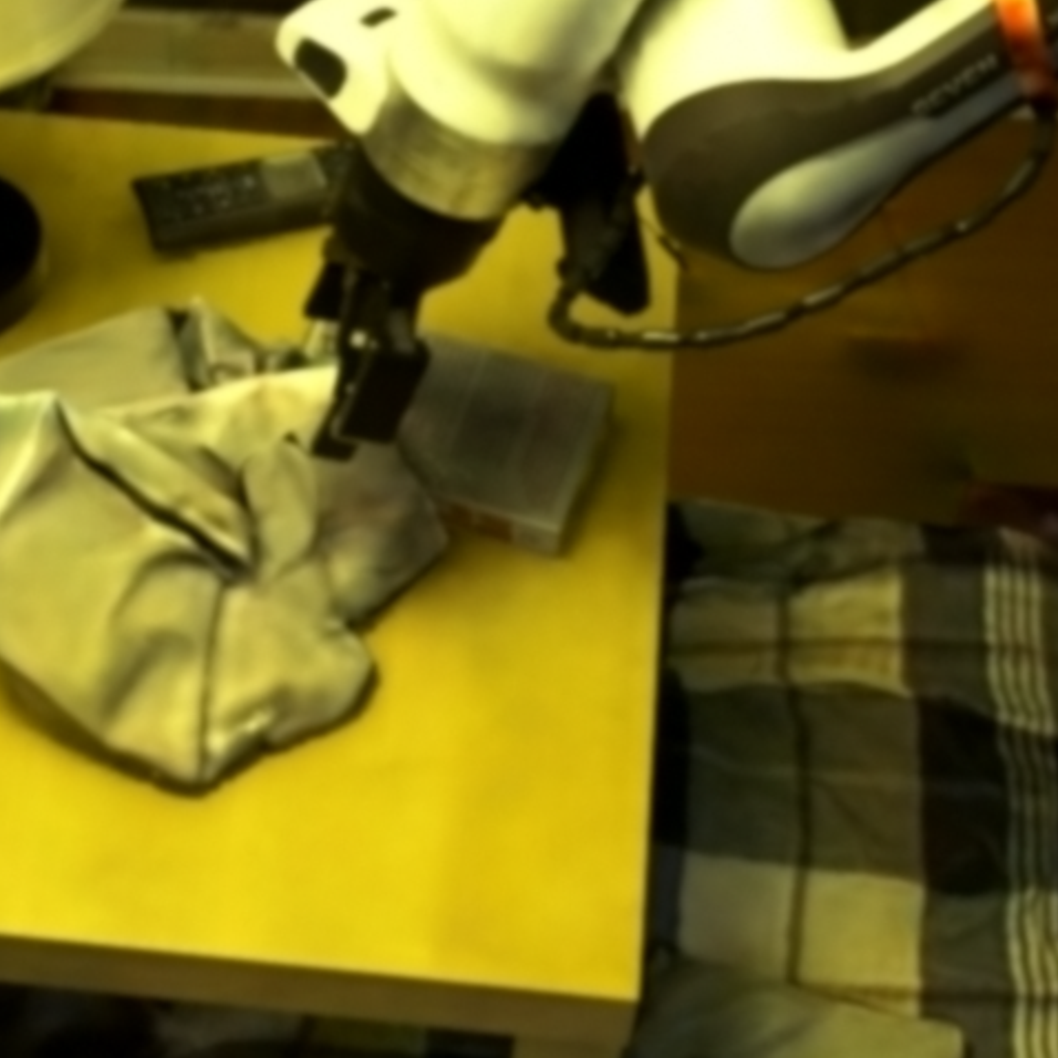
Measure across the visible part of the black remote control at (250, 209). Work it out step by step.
True size ≈ 4.6 cm
Edges: (242, 162), (256, 238)
Size in pixels = sqrt((256 - 242)^2 + (238 - 162)^2) = 77 px
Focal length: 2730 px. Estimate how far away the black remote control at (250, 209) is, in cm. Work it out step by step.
Depth = focal length * true size / size in pixels = 2730 * 4.6 / 77 = 163.1 cm
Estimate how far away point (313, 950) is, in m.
1.295
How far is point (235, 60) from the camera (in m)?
3.165
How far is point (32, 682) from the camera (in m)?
1.322
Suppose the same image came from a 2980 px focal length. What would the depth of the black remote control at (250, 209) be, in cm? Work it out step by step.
Depth = focal length * true size / size in pixels = 2980 * 4.6 / 77 = 178.0 cm
